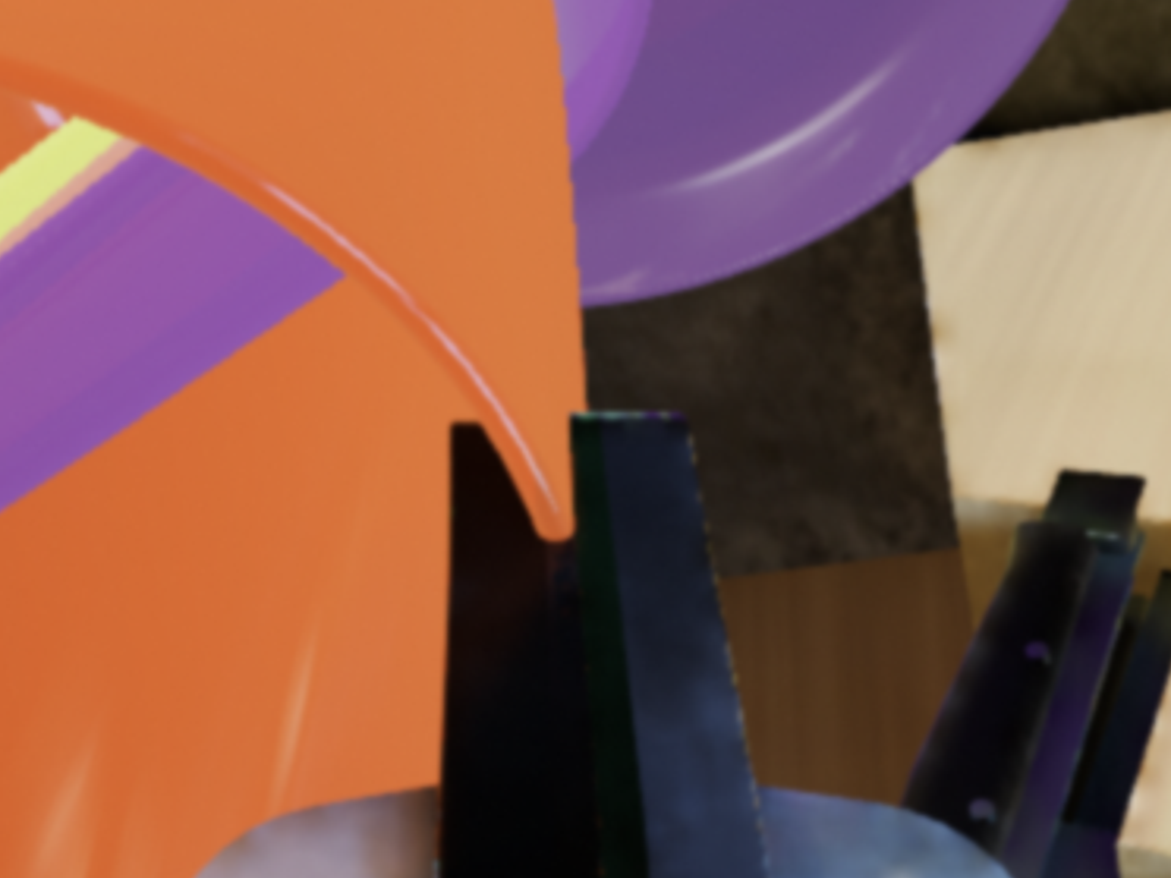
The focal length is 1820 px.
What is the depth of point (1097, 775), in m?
0.246
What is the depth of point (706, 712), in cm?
8.4
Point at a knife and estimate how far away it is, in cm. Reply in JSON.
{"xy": [1052, 612], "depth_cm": 25.7}
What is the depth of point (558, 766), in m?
0.082
